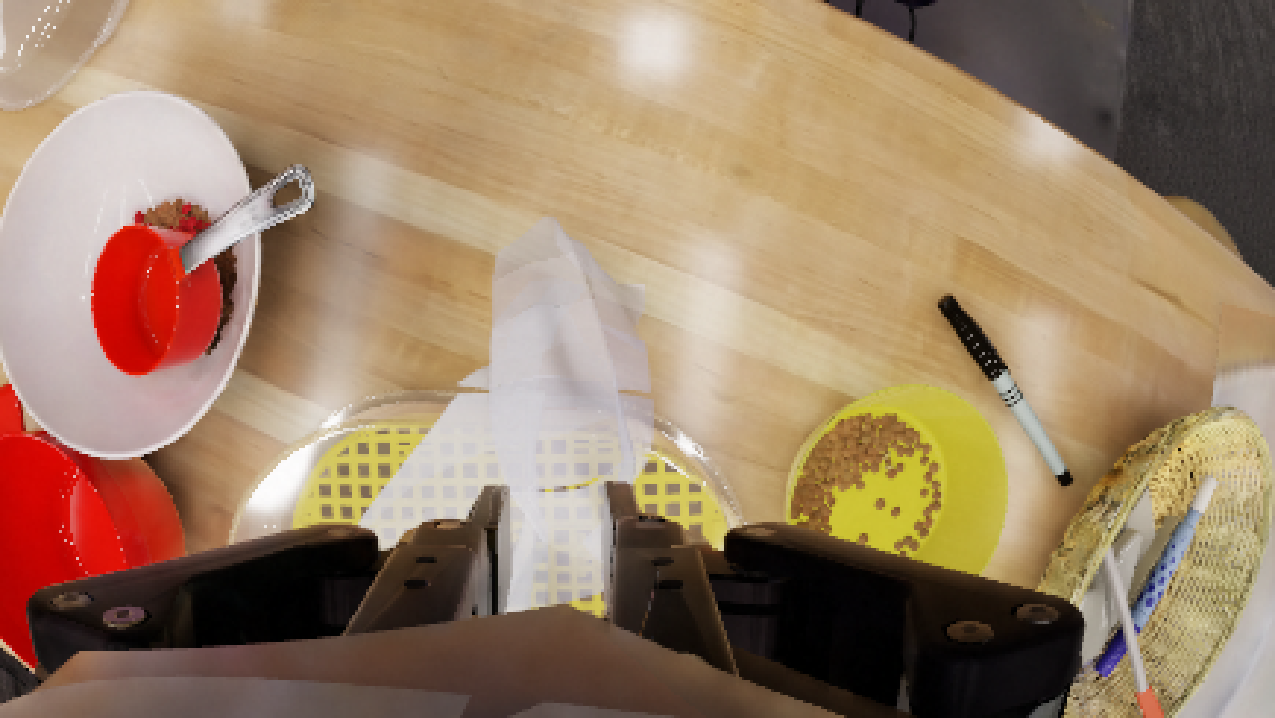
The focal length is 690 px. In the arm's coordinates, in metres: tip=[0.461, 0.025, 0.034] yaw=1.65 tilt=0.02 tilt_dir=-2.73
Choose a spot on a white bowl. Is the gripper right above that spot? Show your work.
White bowl: at (109, 139)
Going straight down, the gripper lands at: (568, 467)
Offset right in the picture ~ -0.239 m
Offset up in the picture ~ 0.148 m
Picture right, in the arm's axes = (cos(yaw), sin(yaw)) = (cos(1.65), sin(1.65)) = (-0.079, 0.997)
Picture up, in the arm's axes = (-sin(yaw), cos(yaw)) = (-0.997, -0.079)
Move = offset right * picture right + offset up * picture up = -0.239 * (-0.079, 0.997) + 0.148 * (-0.997, -0.079) = (-0.129, -0.250) m
New position = tip + move = (0.461, 0.025) + (-0.129, -0.250) = (0.332, -0.225) m
Length of the move = sqrt((-0.129)**2 + (-0.250)**2) = 0.281 m
Lined up (within 0.02 m)? 0.281 >= 0.02, so no
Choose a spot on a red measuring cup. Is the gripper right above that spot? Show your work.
Red measuring cup: at (171, 285)
Going straight down, the gripper lands at: (568, 467)
Offset right in the picture ~ -0.208 m
Offset up in the picture ~ 0.073 m
Picture right, in the arm's axes = (cos(yaw), sin(yaw)) = (cos(1.65), sin(1.65)) = (-0.079, 0.997)
Picture up, in the arm's axes = (-sin(yaw), cos(yaw)) = (-0.997, -0.079)
Move = offset right * picture right + offset up * picture up = -0.208 * (-0.079, 0.997) + 0.073 * (-0.997, -0.079) = (-0.056, -0.213) m
New position = tip + move = (0.461, 0.025) + (-0.056, -0.213) = (0.405, -0.188) m
Length of the move = sqrt((-0.056)**2 + (-0.213)**2) = 0.220 m
Lined up (within 0.02 m)? 0.220 >= 0.02, so no
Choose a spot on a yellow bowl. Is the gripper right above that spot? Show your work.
Yellow bowl: at (977, 452)
Going straight down, the gripper lands at: (568, 467)
Offset right in the picture ~ 0.205 m
Offset up in the picture ~ -0.011 m, ignoring height (the point only appears above the landing spot because of the viewpoint)
Picture right, in the arm's axes = (cos(yaw), sin(yaw)) = (cos(1.65), sin(1.65)) = (-0.079, 0.997)
Picture up, in the arm's axes = (-sin(yaw), cos(yaw)) = (-0.997, -0.079)
Move = offset right * picture right + offset up * picture up = 0.205 * (-0.079, 0.997) + (-0.011) * (-0.997, -0.079) = (-0.005, 0.205) m
New position = tip + move = (0.461, 0.025) + (-0.005, 0.205) = (0.456, 0.230) m
Length of the move = sqrt((-0.005)**2 + 0.205**2) = 0.205 m
Lined up (within 0.02 m)? 0.205 >= 0.02, so no
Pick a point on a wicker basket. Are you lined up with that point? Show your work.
Wicker basket: at (1074, 570)
Going straight down, the gripper lands at: (568, 467)
Offset right in the picture ~ 0.264 m
Offset up in the picture ~ -0.076 m
Picture right, in the arm's axes = (cos(yaw), sin(yaw)) = (cos(1.65), sin(1.65)) = (-0.079, 0.997)
Picture up, in the arm's axes = (-sin(yaw), cos(yaw)) = (-0.997, -0.079)
Move = offset right * picture right + offset up * picture up = 0.264 * (-0.079, 0.997) + (-0.076) * (-0.997, -0.079) = (0.055, 0.269) m
New position = tip + move = (0.461, 0.025) + (0.055, 0.269) = (0.516, 0.294) m
Length of the move = sqrt(0.055**2 + 0.269**2) = 0.275 m
Lined up (within 0.02 m)? 0.275 >= 0.02, so no
